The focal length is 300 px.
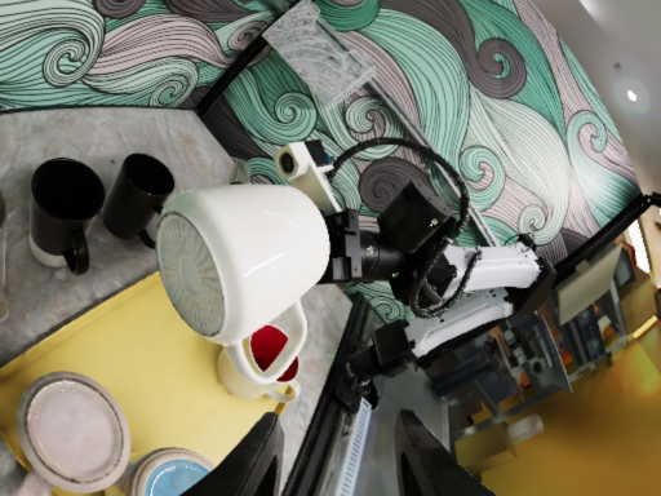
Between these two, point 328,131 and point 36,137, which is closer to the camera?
point 36,137

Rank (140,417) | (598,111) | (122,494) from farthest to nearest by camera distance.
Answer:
1. (598,111)
2. (140,417)
3. (122,494)

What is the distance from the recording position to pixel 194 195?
5.62 inches

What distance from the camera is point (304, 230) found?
0.580ft

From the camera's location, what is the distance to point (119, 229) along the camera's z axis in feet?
1.127

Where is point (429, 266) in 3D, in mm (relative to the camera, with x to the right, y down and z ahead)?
(105, 20, 311)

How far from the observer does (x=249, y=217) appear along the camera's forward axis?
14.7 centimetres

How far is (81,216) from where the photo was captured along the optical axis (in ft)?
0.911

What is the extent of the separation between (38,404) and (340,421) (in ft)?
1.575

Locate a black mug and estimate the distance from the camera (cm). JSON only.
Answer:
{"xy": [138, 196], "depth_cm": 31.8}

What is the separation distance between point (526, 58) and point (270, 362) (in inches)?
35.41

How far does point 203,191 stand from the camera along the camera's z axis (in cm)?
14.8

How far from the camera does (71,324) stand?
229 mm

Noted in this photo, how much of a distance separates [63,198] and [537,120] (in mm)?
965

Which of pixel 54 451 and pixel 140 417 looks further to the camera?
pixel 140 417

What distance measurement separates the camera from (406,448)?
7.1cm

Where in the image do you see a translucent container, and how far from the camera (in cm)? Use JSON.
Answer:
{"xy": [242, 165], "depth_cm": 67.0}

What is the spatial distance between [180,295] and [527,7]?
973 mm

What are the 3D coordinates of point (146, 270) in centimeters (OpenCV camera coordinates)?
(-25.8, 3.2, 36.9)

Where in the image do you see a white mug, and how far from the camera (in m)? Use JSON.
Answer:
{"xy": [217, 234], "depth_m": 0.133}
